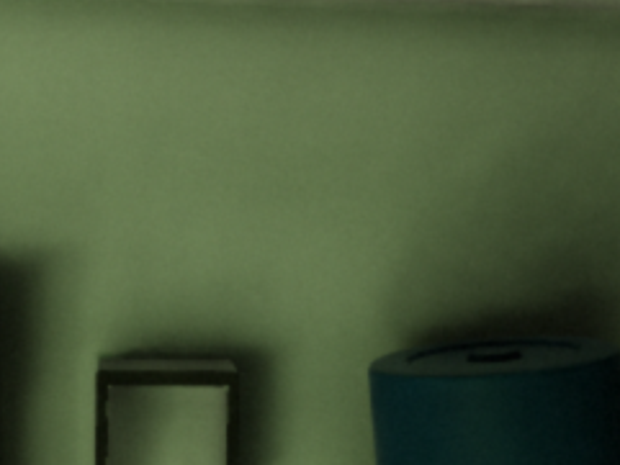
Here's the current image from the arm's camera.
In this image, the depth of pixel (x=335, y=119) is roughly 9 in.
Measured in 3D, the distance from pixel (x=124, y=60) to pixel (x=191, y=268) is 1 in.
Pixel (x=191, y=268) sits 8 in from the camera.
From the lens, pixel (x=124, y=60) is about 8 in away.
